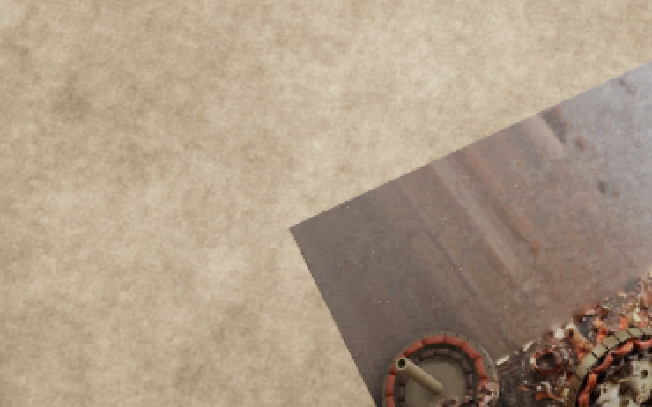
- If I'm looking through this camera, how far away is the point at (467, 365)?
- Around 1.71 m.
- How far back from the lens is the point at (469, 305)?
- That's 1.81 m.
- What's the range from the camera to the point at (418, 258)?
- Its depth is about 1.85 m.
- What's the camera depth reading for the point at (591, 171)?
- Roughly 1.87 m from the viewpoint.
